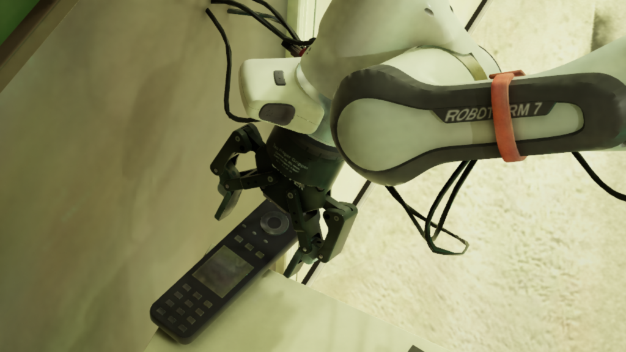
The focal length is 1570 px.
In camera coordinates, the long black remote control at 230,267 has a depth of 5.1 ft.
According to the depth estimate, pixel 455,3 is 8.3 ft from the camera.
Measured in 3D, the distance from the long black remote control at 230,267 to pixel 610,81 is 1.6 ft.
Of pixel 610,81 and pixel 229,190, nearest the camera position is pixel 610,81.
